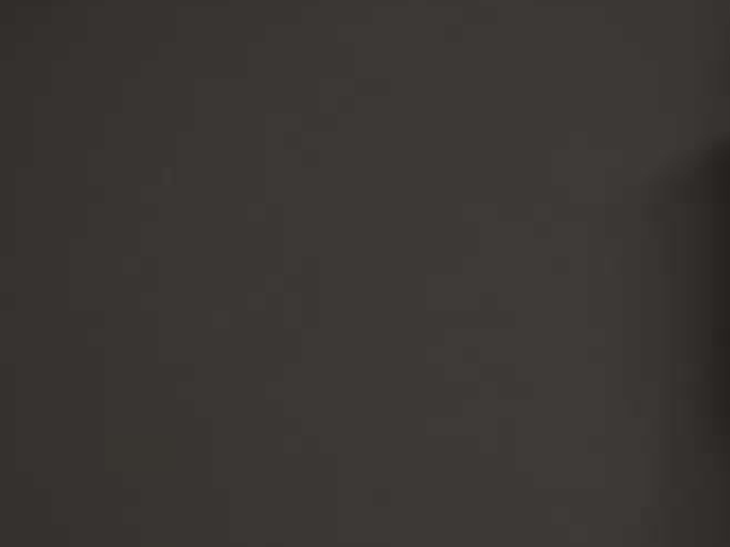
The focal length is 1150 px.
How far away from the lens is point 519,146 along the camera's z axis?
0.890 ft

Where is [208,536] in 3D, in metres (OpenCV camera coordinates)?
(-0.032, 0.055, 0.245)

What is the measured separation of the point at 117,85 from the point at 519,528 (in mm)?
168

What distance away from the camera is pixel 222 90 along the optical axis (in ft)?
1.01

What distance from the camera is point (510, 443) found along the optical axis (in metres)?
0.23

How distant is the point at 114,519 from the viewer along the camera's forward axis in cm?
25.5

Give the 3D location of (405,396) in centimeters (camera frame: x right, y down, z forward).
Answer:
(0.9, 2.6, 24.8)

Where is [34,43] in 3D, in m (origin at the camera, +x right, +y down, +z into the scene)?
(-0.090, -0.063, 0.338)

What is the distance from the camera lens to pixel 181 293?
280 millimetres

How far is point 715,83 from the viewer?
26.3 centimetres

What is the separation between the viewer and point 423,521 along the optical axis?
9.13 inches

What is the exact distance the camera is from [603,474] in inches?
8.84

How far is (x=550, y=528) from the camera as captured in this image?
22.3 centimetres

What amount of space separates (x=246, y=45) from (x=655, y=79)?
0.360 feet
